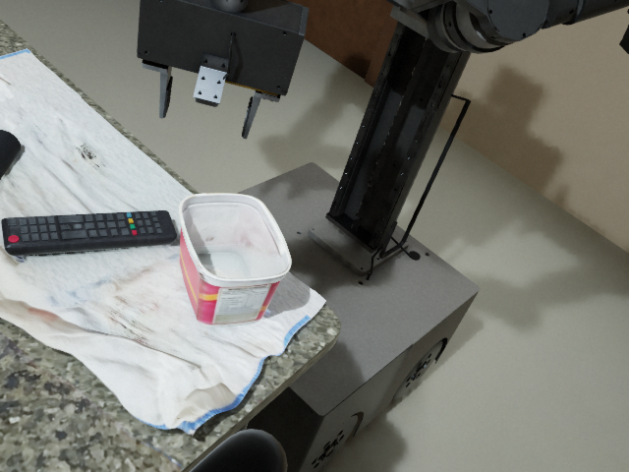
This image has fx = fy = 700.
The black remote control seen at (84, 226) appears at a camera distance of 71.5 centimeters.
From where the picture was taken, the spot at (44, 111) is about 87.7 centimeters away.
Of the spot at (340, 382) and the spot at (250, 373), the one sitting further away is the spot at (340, 382).
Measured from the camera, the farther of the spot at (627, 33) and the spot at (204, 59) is the spot at (627, 33).
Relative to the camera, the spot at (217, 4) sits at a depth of 64.8 centimeters.
